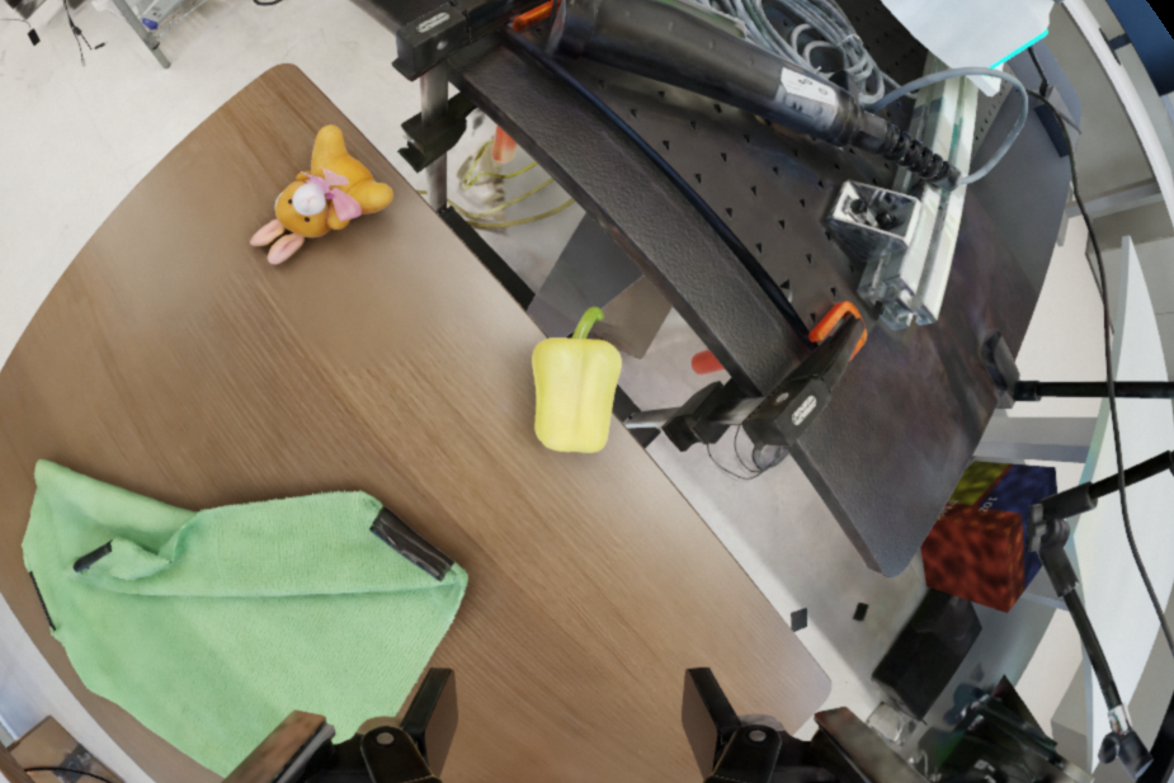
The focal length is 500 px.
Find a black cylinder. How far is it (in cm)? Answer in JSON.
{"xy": [687, 33], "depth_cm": 18.7}
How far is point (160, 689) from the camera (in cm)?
22.9
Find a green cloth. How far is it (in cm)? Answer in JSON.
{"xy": [254, 641], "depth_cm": 24.5}
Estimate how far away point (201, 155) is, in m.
0.23
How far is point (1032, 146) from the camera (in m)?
0.34
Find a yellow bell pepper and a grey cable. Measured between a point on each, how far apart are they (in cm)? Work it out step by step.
Yellow bell pepper: at (567, 378), depth ≈ 23.8 cm
Grey cable: at (937, 75), depth ≈ 16.6 cm
Offset in the image plane ≈ 25.9 cm
Depth offset = 23.8 − 16.6 = 7.2 cm
Distance = √(offset in the image plane² + depth offset²) = √(25.9² + 7.2²) = 26.9 cm
